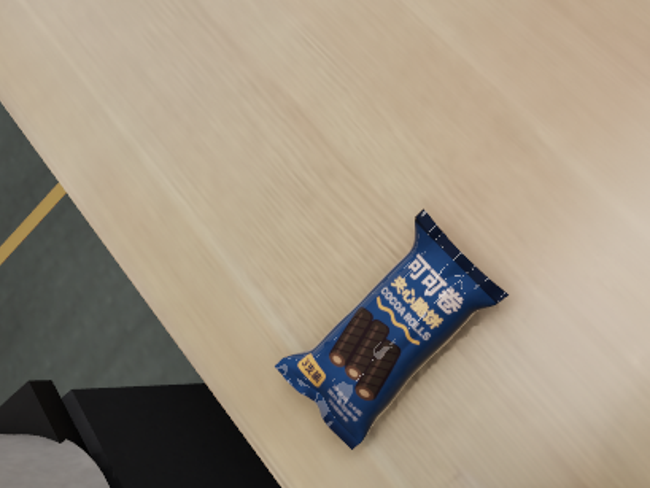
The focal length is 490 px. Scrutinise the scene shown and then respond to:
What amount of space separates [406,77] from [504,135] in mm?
73

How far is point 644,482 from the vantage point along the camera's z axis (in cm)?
18.7

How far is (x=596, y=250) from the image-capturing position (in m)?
0.226

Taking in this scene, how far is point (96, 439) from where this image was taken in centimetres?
36.6

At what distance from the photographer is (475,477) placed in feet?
0.757

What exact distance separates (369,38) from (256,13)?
0.085 metres

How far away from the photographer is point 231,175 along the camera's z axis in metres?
0.357

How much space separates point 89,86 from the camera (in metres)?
0.436

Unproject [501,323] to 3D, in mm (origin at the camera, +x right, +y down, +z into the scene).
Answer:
(97, 43, 243)

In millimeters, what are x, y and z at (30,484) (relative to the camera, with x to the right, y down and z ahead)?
(-150, 139, 325)

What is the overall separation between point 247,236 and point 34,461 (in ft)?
0.584

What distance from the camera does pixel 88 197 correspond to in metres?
0.414

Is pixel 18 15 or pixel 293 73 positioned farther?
pixel 18 15

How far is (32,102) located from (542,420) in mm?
425

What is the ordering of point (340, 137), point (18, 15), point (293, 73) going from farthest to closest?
point (18, 15) > point (293, 73) > point (340, 137)

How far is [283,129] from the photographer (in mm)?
345
